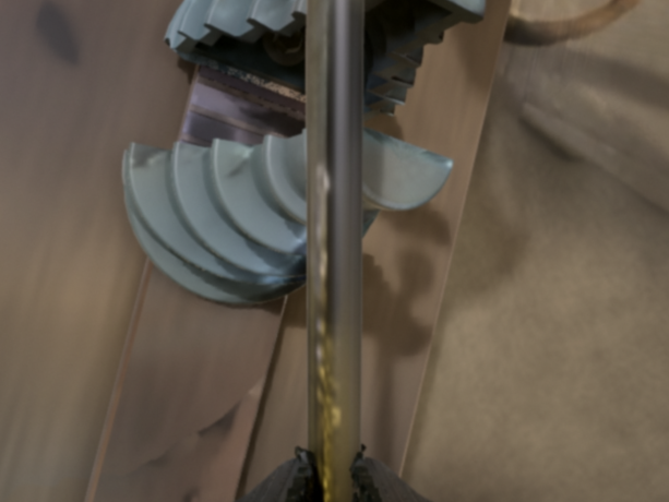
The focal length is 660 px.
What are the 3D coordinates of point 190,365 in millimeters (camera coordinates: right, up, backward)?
(-73, -58, -335)

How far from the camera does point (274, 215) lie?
257mm

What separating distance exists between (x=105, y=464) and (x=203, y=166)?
0.514 feet

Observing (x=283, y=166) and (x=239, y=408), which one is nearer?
(x=283, y=166)

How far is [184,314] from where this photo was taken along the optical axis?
333mm

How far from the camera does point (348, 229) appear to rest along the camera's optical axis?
0.112m

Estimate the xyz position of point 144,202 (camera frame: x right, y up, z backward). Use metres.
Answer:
(-0.083, 0.021, -0.288)

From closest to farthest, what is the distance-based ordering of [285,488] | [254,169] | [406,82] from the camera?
[285,488]
[254,169]
[406,82]

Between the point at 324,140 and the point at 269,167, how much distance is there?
12.2 centimetres

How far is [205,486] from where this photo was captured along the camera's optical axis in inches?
13.36

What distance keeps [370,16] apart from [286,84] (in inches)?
3.49

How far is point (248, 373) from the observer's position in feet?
1.139

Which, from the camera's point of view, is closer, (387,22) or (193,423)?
(387,22)

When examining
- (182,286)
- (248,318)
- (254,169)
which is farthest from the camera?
(248,318)

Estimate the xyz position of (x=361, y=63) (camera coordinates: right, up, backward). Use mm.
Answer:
(5, 31, -110)

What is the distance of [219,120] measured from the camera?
33.6 centimetres

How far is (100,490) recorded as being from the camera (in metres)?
0.318

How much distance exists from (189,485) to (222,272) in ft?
0.381

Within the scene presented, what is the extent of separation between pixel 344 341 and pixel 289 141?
0.416 ft

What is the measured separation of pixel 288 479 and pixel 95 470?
0.251 metres

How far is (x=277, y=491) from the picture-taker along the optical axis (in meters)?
0.097

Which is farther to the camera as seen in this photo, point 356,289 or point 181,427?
point 181,427

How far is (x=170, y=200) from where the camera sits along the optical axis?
292mm
